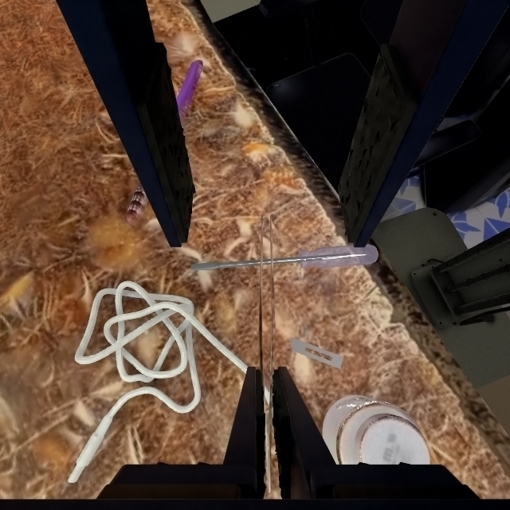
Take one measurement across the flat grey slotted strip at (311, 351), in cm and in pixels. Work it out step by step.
Real size ≈ 4.0 cm
Opposite edges: (290, 343), (341, 363)
Apparent size = √((341 − 290)² + (363 − 343)²) = 55 px
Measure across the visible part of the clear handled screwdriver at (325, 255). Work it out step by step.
Real size ≈ 1.6 cm
Opposite edges: (325, 247), (326, 267)
Apparent size = √((326 − 325)² + (267 − 247)²) = 20 px
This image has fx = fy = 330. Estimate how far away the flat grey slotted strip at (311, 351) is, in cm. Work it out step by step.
Distance from the camera = focal length × real size ÷ apparent size = 330 × 4.0 ÷ 55 = 24.0 cm
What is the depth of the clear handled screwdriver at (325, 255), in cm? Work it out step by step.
Distance from the camera = focal length × real size ÷ apparent size = 330 × 1.6 ÷ 20 = 26.4 cm
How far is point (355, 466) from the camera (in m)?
0.062
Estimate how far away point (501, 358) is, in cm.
89.0
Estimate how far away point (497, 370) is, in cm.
88.0
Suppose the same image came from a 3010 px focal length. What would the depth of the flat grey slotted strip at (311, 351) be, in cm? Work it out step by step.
Distance from the camera = focal length × real size ÷ apparent size = 3010 × 4.0 ÷ 55 = 218.9 cm
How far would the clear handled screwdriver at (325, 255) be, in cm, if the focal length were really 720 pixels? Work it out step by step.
Distance from the camera = focal length × real size ÷ apparent size = 720 × 1.6 ÷ 20 = 57.6 cm
